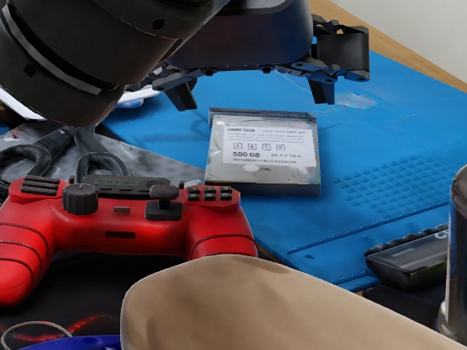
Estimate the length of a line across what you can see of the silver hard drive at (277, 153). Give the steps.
True span: about 7.1 cm
Edges: (209, 150), (318, 156)
Span in the image = sqrt((318 - 209)^2 + (156 - 150)^2) = 109 px
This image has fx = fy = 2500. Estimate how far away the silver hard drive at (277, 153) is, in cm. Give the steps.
Distance from the camera = focal length * true span / span in the image = 2500 * 7.1 / 109 = 162.8 cm
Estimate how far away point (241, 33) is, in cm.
143.5
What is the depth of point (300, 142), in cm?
164.5
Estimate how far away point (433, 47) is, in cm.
192.9
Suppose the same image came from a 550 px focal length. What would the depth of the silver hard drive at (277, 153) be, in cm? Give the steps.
Distance from the camera = focal length * true span / span in the image = 550 * 7.1 / 109 = 35.8 cm
